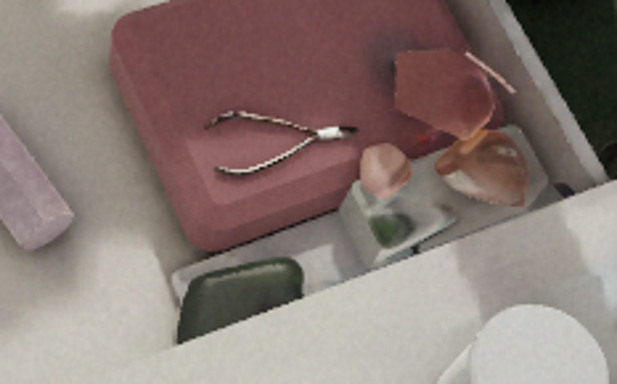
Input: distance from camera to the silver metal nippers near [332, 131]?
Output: The range from the camera to the silver metal nippers near [332, 131] is 87.1 centimetres.
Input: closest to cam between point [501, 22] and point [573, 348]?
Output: Between point [573, 348] and point [501, 22], the nearer to the camera turns out to be point [573, 348].
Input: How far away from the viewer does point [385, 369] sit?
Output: The scene depth at point [385, 369] is 77.0 centimetres.
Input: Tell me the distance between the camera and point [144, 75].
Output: The z-distance from the camera to point [144, 75] is 87.2 centimetres.
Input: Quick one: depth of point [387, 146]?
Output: Point [387, 146] sits 87.0 centimetres from the camera.
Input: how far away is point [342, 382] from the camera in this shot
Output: The scene depth at point [342, 382] is 76.2 centimetres.
